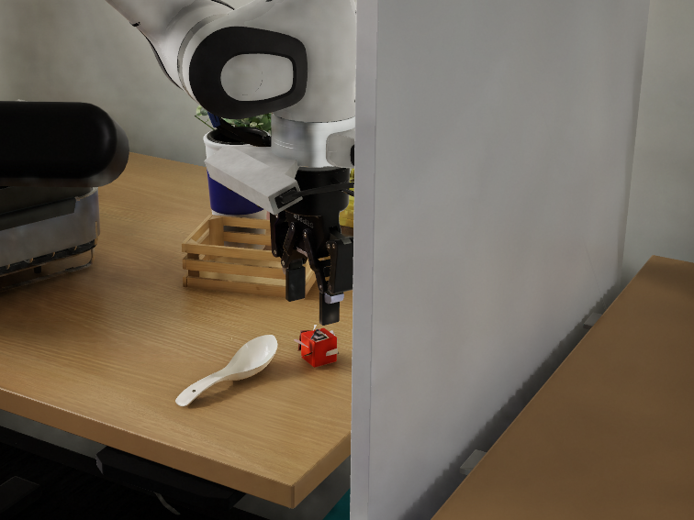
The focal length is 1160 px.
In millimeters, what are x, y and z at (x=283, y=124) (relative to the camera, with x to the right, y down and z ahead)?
(-63, -134, 1145)

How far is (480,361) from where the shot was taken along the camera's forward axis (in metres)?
1.171

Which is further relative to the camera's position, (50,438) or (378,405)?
(50,438)

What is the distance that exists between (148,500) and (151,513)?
0.153 feet

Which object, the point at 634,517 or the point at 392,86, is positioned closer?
the point at 392,86

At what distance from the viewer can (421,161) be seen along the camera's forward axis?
0.955m

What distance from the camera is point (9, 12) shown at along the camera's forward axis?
83.40 inches

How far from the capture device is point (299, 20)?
3.592ft

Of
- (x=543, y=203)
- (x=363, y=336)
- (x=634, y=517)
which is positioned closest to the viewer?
(x=363, y=336)

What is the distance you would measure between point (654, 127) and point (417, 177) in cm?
75.6

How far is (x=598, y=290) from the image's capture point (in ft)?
4.910

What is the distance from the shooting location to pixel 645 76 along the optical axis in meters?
1.586

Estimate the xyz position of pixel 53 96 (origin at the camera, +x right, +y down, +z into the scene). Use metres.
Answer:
(-0.540, -0.301, 2.134)

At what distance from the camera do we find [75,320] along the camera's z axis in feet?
4.516

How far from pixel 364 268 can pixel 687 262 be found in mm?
783

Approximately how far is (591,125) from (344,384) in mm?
415

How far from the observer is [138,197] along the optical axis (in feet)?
5.849
